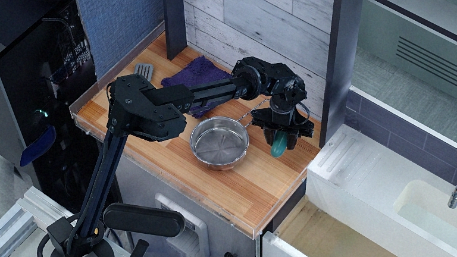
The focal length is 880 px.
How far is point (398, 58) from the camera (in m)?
2.175
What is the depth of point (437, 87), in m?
2.160
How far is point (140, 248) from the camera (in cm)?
101.0
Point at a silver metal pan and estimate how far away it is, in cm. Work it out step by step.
Position in the image: (210, 148)
Edge pixels: (227, 117), (242, 161)
Apparent size = sqrt((242 - 227)**2 + (161 - 117)**2) = 46 px
Actual size ~ 8.1 cm
Depth = focal length * actual size / apparent size = 880 * 8.1 / 46 = 155.0 cm
